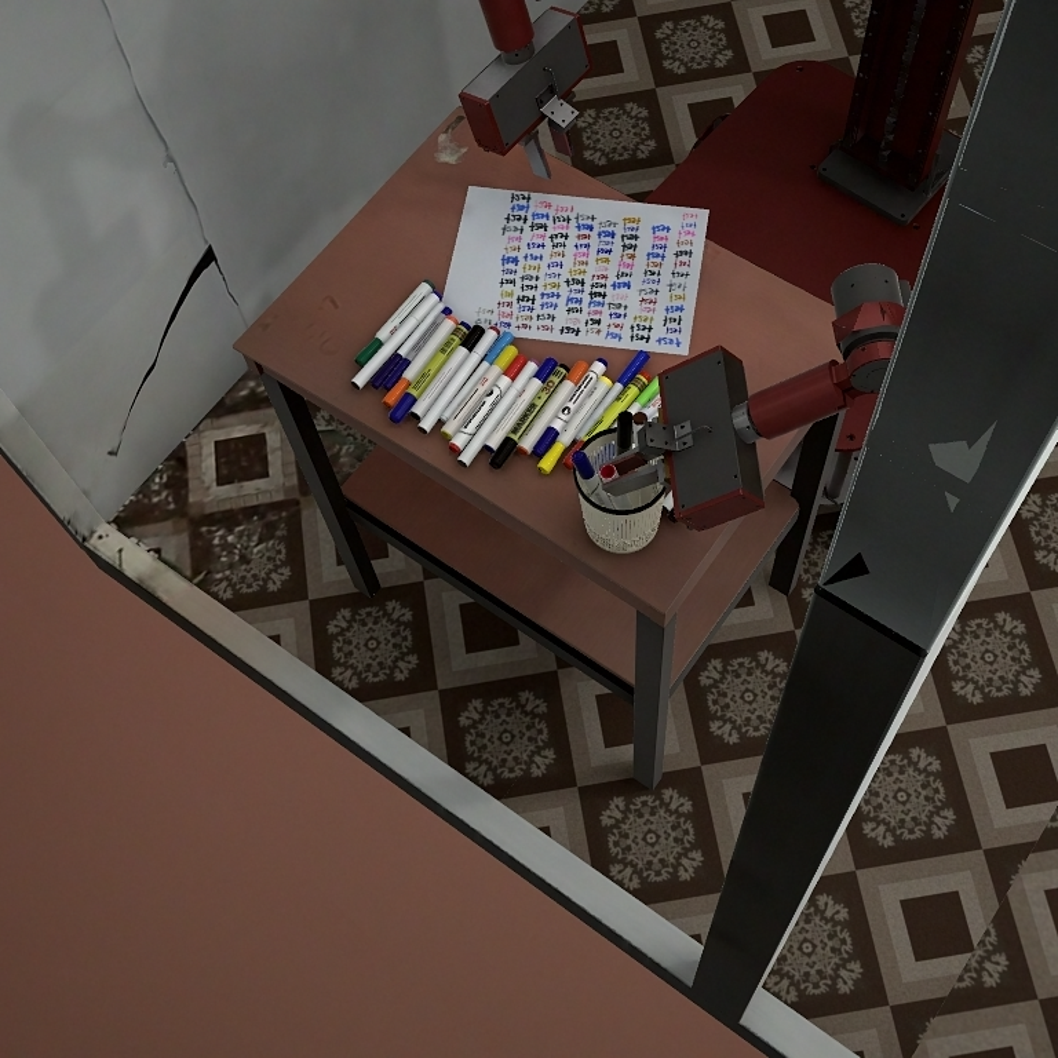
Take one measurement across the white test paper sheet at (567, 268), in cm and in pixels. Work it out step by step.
Real size ≈ 29.9 cm
Endpoints: (451, 256), (698, 282)
Size in pixels = √((698 - 451)² + (282 - 256)²) = 248 px
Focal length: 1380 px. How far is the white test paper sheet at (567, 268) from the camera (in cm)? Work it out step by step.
Depth = focal length · real size / size in pixels = 1380 · 29.9 / 248 = 166.4 cm
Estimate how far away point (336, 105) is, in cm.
232.5
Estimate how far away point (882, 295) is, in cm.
121.9
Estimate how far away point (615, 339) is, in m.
1.607
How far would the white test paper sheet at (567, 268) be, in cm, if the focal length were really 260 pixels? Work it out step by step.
Depth = focal length · real size / size in pixels = 260 · 29.9 / 248 = 31.3 cm
